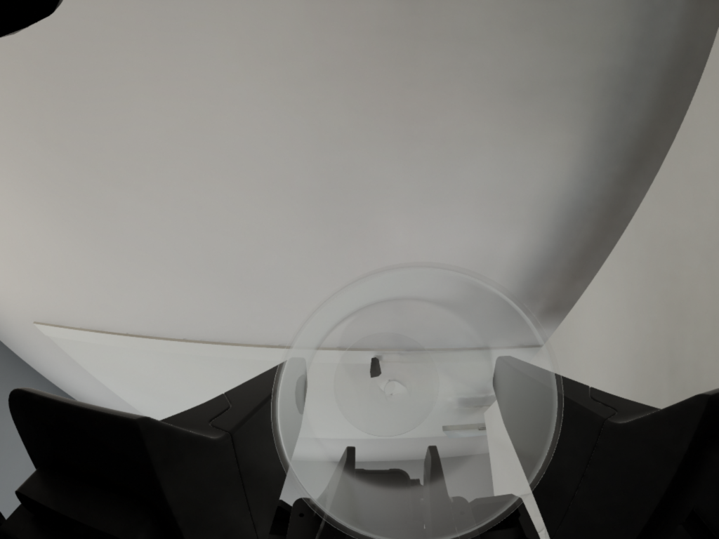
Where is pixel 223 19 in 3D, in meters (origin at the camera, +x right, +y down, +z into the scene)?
(-0.158, -0.292, 0.341)

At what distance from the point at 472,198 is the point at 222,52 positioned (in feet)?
1.380

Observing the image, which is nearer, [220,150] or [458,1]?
[458,1]

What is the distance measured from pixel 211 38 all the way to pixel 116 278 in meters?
0.588

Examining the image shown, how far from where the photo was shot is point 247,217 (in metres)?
0.585

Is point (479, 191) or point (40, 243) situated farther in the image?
point (40, 243)

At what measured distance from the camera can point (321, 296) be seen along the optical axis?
2.470ft

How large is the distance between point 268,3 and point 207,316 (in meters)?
0.682

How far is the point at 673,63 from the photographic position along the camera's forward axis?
33.8cm

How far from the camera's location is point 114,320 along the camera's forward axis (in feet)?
2.762

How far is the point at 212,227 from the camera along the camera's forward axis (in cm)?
59.8

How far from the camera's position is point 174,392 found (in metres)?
1.228

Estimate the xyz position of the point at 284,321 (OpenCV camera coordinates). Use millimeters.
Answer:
(-173, 120, 828)

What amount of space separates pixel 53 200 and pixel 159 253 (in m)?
0.250

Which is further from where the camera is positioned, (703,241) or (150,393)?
(150,393)

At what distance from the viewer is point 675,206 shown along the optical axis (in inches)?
10.26

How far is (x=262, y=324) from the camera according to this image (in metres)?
0.838
